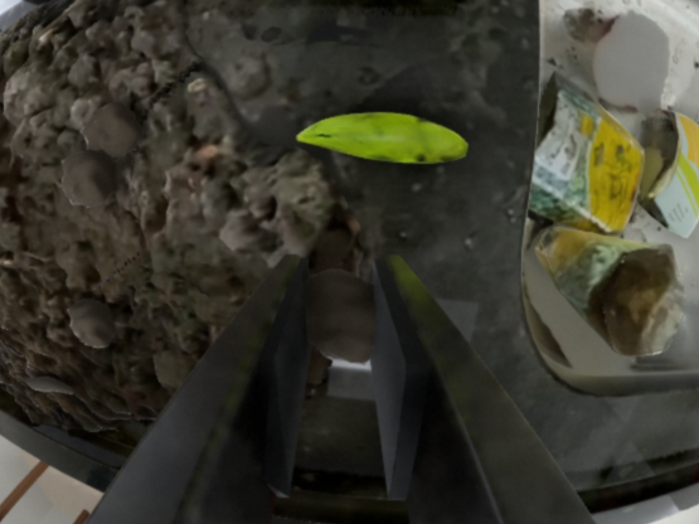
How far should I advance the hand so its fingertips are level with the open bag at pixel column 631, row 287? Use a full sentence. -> Along the gripper's pointing direction, the open bag at pixel column 631, row 287 lies ahead of the fingertips by 3.8 in.
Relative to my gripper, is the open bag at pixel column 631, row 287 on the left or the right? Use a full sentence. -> To grasp the open bag at pixel column 631, row 287, the jaws have to slide right.
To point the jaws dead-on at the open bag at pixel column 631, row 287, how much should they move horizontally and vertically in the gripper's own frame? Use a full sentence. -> The in-plane displacement from the gripper axis to the open bag at pixel column 631, row 287 amounts to 8.3 in right and 1.2 in down.
